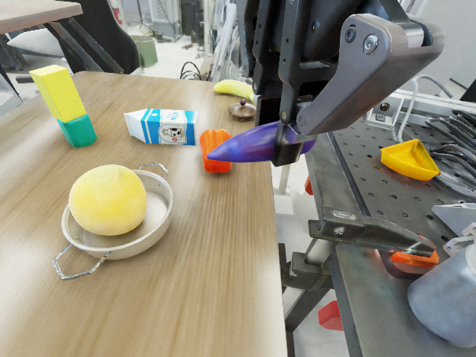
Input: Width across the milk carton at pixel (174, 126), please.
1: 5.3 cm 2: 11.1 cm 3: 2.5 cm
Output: 1
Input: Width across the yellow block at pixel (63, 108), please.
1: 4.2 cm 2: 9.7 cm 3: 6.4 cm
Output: 1
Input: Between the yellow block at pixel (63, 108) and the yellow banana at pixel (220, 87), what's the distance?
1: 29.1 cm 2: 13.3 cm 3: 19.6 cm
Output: 1
